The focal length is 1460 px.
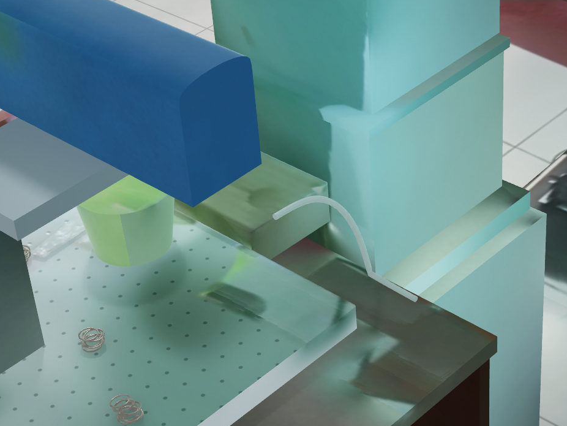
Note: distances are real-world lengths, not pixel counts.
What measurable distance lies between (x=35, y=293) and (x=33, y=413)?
0.180m

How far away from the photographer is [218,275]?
148.9cm

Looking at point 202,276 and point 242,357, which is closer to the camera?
point 242,357

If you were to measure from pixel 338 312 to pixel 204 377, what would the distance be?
153 millimetres

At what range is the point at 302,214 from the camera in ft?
5.118

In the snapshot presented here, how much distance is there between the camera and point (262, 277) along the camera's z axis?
4.859 ft

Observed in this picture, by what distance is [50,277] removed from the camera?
150.7 cm

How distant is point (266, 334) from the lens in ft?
4.615

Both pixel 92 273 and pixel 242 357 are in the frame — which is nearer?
pixel 242 357

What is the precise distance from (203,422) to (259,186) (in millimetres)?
343

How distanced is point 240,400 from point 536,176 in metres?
1.503

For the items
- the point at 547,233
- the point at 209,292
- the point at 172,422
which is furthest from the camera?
the point at 547,233

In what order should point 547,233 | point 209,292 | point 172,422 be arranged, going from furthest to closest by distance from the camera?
1. point 547,233
2. point 209,292
3. point 172,422

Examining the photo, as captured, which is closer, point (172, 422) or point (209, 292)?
point (172, 422)

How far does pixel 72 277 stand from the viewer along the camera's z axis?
4.938 feet

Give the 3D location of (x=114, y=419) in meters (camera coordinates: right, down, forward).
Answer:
(-0.153, 0.187, 1.326)

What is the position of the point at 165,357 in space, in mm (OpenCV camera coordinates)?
(-113, 137, 1391)

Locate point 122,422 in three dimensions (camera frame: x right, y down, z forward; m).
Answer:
(-0.144, 0.188, 1.313)

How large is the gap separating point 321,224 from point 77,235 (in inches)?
10.37

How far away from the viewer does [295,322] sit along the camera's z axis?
141.8 centimetres

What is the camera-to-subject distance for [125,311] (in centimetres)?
145.3

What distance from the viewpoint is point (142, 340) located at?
1414 mm

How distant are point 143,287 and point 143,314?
4.5cm
